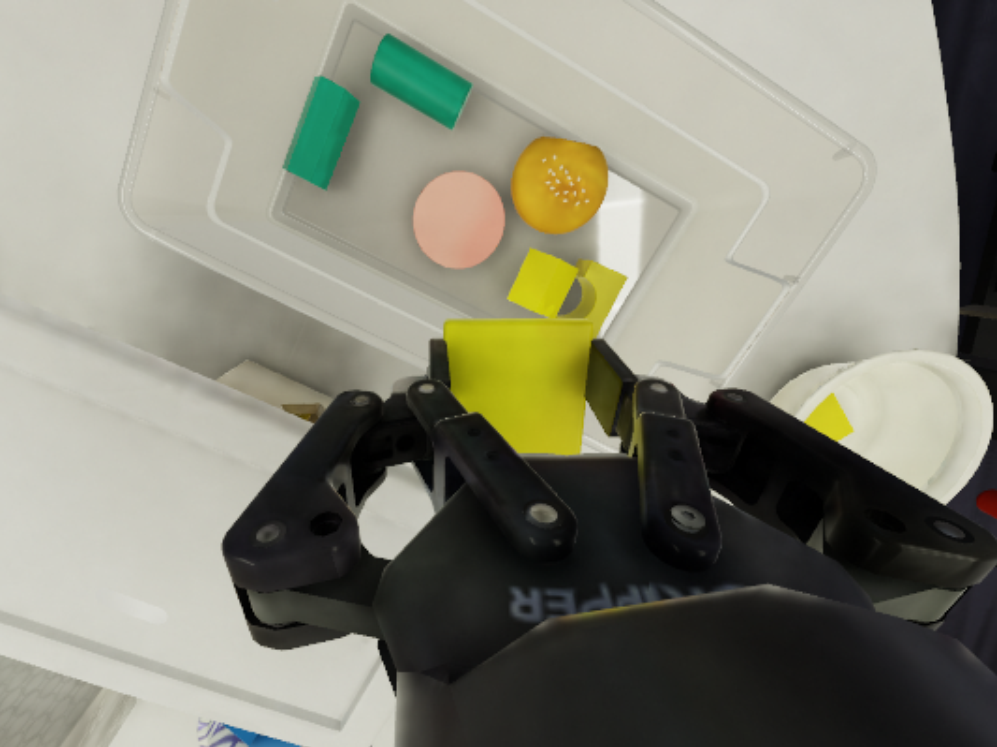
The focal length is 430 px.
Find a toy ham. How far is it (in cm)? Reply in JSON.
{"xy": [451, 205], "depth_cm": 30.3}
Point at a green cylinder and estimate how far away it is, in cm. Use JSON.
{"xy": [446, 98], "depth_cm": 26.8}
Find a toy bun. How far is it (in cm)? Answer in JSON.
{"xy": [550, 175], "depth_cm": 29.0}
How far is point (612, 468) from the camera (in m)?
0.10
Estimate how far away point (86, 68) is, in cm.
28.8
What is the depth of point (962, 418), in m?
0.32
